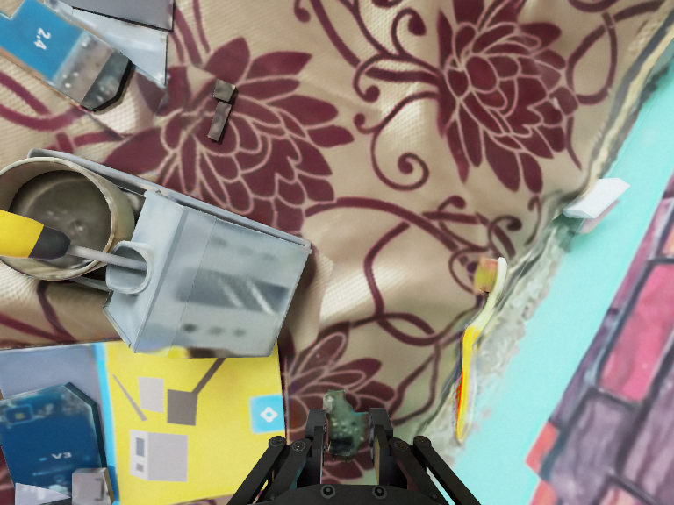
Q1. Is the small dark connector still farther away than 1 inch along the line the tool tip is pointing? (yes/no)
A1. Yes.

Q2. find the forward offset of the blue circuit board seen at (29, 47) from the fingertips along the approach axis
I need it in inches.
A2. 0.8 inches.

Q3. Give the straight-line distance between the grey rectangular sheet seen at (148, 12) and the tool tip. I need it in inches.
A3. 10.8 inches.

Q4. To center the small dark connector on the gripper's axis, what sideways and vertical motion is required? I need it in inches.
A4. 3.3 inches to the left, 7.4 inches up.

